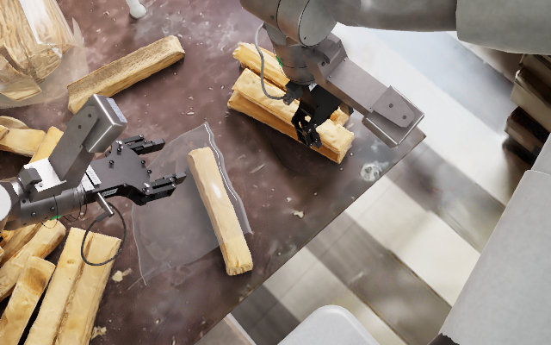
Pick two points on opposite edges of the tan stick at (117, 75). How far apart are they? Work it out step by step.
Physical size: about 18.6 cm
Opposite edges: (68, 100), (180, 44)
Apparent size = sqrt((180 - 68)^2 + (100 - 44)^2) = 125 px
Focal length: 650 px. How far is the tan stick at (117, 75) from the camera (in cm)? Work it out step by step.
Depth = focal length * physical size / apparent size = 650 * 18.6 / 125 = 96.7 cm
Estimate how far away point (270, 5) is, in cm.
60.0
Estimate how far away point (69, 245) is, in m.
0.903
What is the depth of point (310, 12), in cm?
58.9
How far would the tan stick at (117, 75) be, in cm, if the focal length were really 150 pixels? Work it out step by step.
Depth = focal length * physical size / apparent size = 150 * 18.6 / 125 = 22.3 cm
